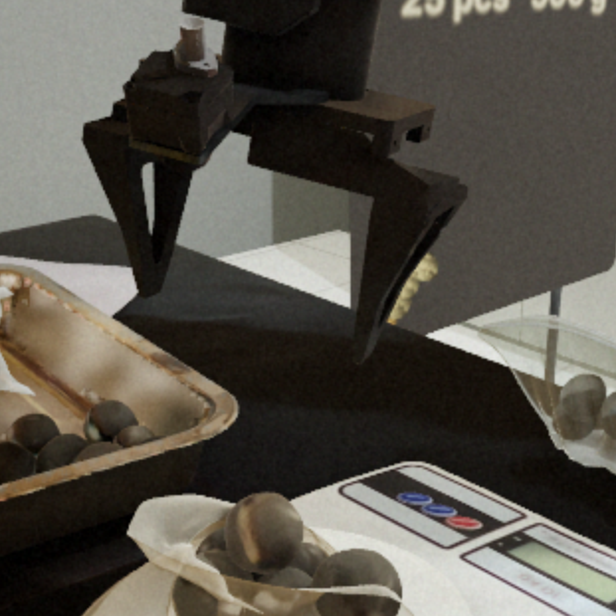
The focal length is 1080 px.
Q: closer to camera: the translucent plastic bag @ (x=169, y=525) or the spot at pixel (x=159, y=405)?
A: the translucent plastic bag @ (x=169, y=525)
Q: closer to camera: the spot at pixel (x=462, y=543) or the grey ball @ (x=258, y=529)?
A: the grey ball @ (x=258, y=529)
Q: closer to camera: the spot at pixel (x=416, y=521) or the spot at pixel (x=294, y=32)?
A: the spot at pixel (x=294, y=32)
Q: closer to camera: the spot at pixel (x=605, y=587) or the spot at pixel (x=86, y=446)?
A: the spot at pixel (x=605, y=587)
Q: distance camera the spot at pixel (x=359, y=513)
Give it in millimetres.
A: 489 millimetres
